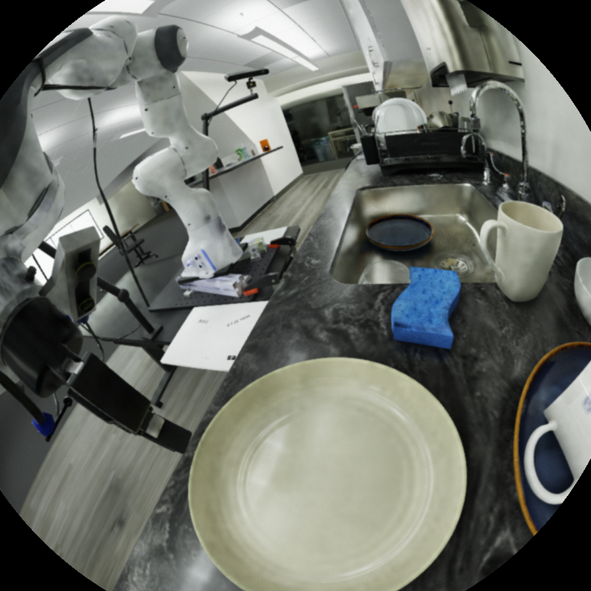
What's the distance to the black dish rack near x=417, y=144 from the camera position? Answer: approximately 65 centimeters
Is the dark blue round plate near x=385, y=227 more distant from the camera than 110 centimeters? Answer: no
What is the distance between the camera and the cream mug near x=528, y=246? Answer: approximately 17 centimeters
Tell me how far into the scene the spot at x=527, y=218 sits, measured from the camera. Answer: approximately 21 centimeters
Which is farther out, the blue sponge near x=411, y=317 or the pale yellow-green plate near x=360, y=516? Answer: the blue sponge
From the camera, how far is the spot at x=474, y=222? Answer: approximately 59 centimeters
